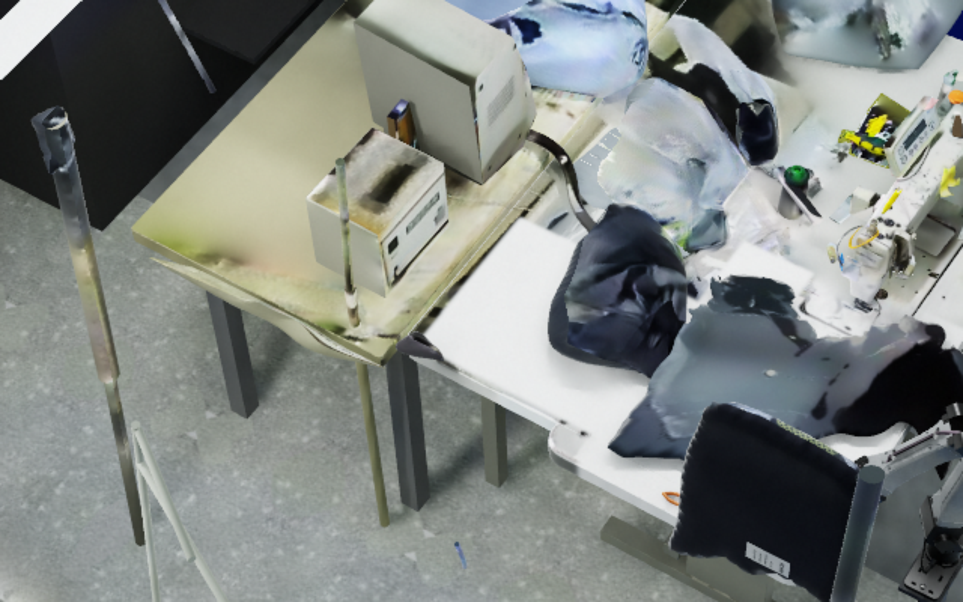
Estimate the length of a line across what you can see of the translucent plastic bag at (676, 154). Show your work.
True size ≈ 27.4 cm
Edge pixels: (647, 209), (705, 101)
Size in the image = √((705 − 647)² + (209 − 101)²) = 123 px
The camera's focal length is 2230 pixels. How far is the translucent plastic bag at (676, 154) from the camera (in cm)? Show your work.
Distance = focal length × true size / size in the image = 2230 × 27.4 / 123 = 496.8 cm
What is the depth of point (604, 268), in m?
4.518
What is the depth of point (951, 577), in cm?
413.7
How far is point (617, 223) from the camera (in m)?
4.611
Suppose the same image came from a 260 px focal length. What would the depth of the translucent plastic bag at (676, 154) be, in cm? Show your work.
Distance = focal length × true size / size in the image = 260 × 27.4 / 123 = 57.9 cm
